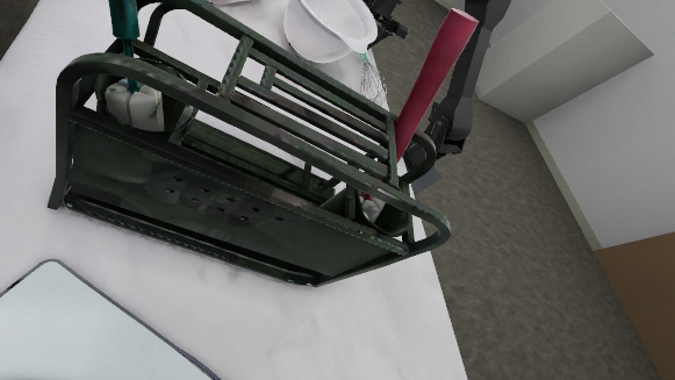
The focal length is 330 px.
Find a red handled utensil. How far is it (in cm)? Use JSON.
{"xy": [436, 64], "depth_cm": 25.9}
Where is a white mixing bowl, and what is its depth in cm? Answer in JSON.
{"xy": [330, 12], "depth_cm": 78.1}
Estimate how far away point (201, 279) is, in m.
0.396
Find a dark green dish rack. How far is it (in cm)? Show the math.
Position in the image: (250, 216)
Edges: (57, 80), (409, 190)
Span in pixels = √((409 − 57)² + (190 − 80)²) = 369 px
Real span ≈ 35.0 cm
Distance = focal length × real span ÷ span in pixels = 330 × 35.0 ÷ 369 = 31.3 cm
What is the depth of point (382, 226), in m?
0.382
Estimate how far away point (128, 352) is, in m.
0.322
